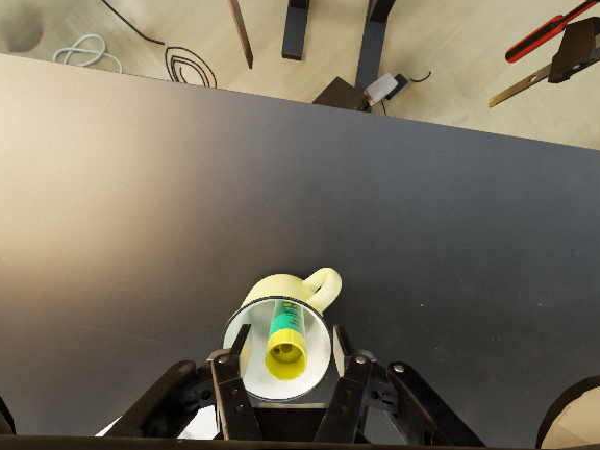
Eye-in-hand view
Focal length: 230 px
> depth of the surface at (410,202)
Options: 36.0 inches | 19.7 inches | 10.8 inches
10.8 inches
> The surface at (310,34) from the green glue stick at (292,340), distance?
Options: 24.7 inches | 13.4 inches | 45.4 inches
45.4 inches
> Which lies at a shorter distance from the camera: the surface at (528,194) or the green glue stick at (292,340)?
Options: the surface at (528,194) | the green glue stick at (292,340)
the green glue stick at (292,340)
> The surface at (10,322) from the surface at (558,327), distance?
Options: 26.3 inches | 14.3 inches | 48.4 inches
26.3 inches
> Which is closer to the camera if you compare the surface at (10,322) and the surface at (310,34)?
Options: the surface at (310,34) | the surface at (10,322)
the surface at (10,322)
